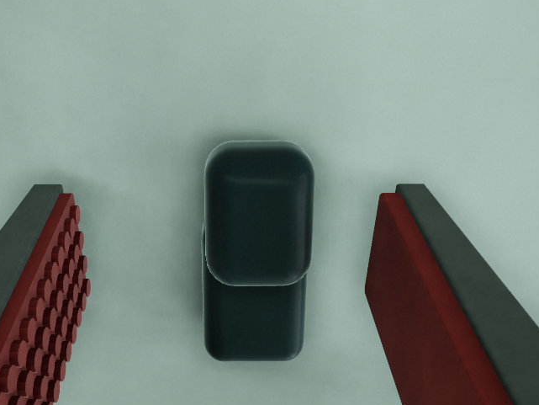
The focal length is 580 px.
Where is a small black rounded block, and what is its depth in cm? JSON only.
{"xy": [270, 297], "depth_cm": 10.6}
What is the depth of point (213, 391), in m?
0.13
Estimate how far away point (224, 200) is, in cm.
8.9
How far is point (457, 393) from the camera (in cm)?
6.5
